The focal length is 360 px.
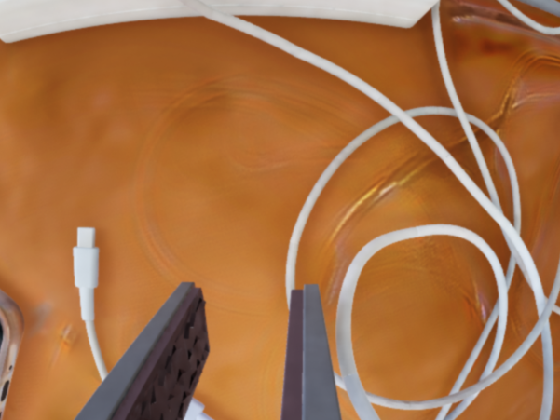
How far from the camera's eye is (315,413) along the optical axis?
0.044 metres

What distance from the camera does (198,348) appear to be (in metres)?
0.077

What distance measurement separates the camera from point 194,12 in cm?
12.4

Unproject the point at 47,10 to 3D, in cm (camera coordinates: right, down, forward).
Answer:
(-8.7, -7.4, 10.3)

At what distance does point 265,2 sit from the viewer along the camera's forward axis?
12.0cm

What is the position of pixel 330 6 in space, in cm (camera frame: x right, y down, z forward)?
(1.8, -7.8, 12.3)

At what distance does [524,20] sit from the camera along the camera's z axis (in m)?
0.118

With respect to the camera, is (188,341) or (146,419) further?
(188,341)

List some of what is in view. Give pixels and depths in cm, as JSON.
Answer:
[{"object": "charging cable plug", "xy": [86, 261], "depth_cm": 11.6}]

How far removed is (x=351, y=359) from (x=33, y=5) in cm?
15.5

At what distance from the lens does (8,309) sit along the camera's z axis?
107mm

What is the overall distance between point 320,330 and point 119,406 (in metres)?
0.038

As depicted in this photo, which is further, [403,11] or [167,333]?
[403,11]

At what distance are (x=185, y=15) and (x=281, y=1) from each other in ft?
0.123

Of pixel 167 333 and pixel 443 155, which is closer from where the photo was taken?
pixel 167 333

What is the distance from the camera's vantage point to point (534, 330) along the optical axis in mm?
103

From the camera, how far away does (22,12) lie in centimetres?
9.9

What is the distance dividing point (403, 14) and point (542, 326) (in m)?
0.132
